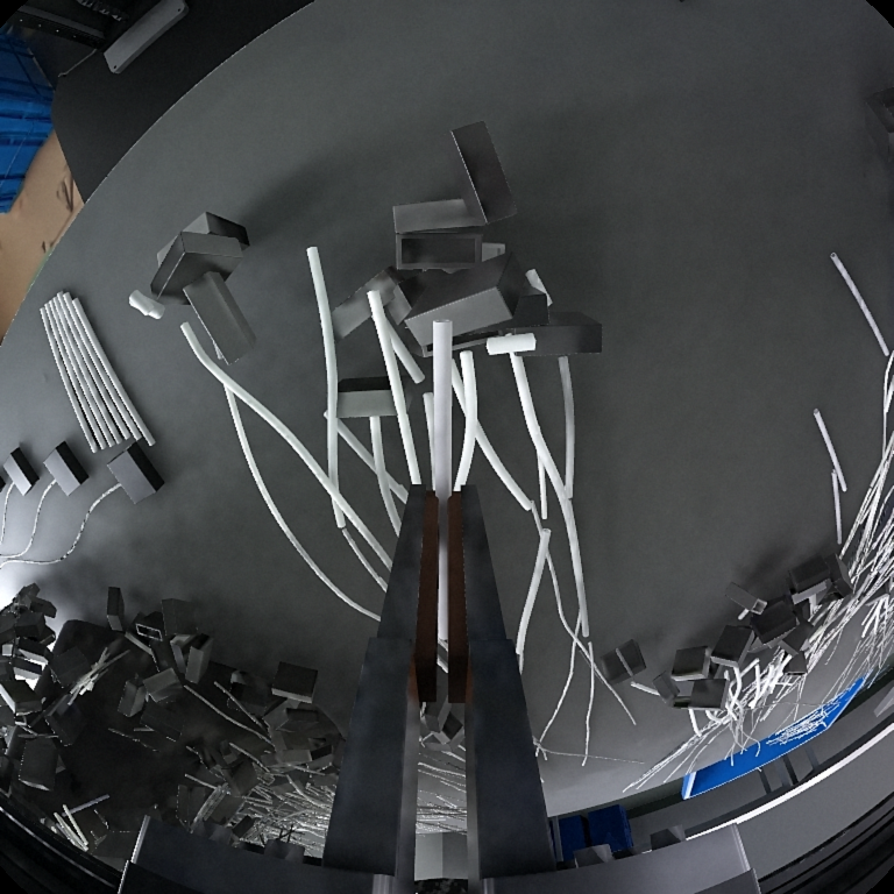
- the thin white rod at column 72, row 359 lateral offset from jaws: left: 20cm
- end effector lateral offset to the dark grey connector at column 147, row 483: left: 16cm
- depth at the dark grey connector at column 147, row 483: 19cm
- estimated depth of the thin white rod at column 72, row 359: 16cm
- Cam view up-or-down from the gripper's centerline for the thin white rod at column 72, row 359: up
